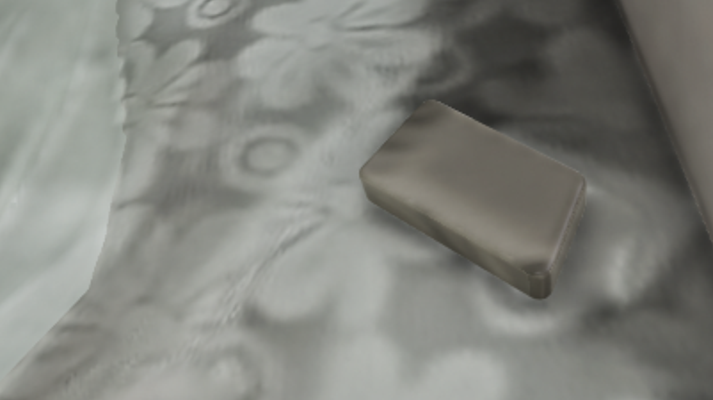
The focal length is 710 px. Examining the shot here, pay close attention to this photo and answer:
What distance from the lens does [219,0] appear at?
331mm

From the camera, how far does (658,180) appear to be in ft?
0.699

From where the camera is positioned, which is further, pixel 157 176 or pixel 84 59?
pixel 84 59

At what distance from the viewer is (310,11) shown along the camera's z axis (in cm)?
30.8

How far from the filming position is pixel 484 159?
0.704 feet

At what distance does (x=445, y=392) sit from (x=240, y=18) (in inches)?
7.88

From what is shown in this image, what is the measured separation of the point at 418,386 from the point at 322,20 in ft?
0.565

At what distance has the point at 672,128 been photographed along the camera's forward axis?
0.213 metres

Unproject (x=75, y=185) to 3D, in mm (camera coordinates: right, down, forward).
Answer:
(-109, -6, 271)

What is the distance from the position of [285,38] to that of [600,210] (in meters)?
0.153

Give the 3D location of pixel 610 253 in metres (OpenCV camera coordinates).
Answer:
(0.071, 0.015, 0.201)

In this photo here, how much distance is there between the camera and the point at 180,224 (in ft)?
0.806

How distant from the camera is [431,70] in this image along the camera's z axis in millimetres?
266

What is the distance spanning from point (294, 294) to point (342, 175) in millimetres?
48

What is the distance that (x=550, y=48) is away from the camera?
0.259 meters

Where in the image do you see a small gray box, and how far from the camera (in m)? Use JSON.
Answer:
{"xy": [504, 200], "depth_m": 0.203}

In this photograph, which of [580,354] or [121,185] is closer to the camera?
[580,354]
